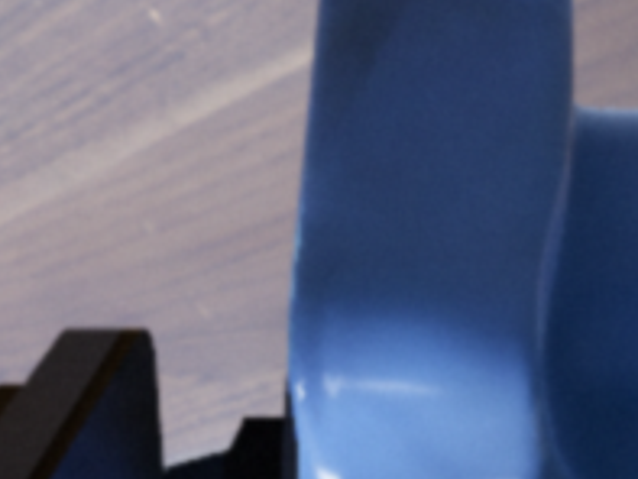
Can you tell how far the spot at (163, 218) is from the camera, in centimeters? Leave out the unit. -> 45.7
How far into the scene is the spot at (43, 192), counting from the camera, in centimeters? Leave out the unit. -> 47.0
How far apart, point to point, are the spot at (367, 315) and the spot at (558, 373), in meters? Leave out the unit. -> 0.027
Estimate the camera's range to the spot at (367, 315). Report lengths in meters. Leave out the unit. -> 0.130
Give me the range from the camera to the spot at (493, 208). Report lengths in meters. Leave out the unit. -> 0.133
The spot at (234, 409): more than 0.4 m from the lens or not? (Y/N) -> Y
